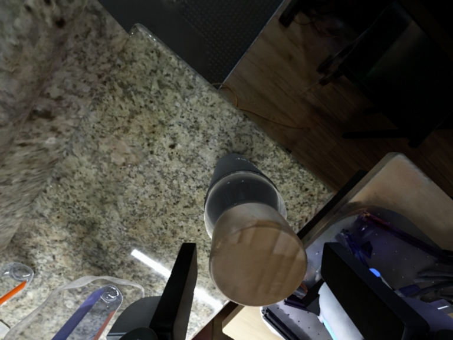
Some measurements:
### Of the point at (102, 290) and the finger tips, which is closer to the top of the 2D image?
The finger tips are nearer the top of the 2D image than the point at (102, 290).

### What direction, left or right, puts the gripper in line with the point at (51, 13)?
left

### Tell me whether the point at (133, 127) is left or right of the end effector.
Looks like left.

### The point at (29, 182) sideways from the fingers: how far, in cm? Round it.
37cm left, approximately.

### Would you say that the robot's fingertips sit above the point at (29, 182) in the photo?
No.

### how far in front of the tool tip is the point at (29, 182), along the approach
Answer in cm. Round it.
Looks like 18cm.

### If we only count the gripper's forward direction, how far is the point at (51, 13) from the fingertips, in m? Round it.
I'd say 0.11m.

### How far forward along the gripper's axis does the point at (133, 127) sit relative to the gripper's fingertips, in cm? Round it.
Something like 21cm.

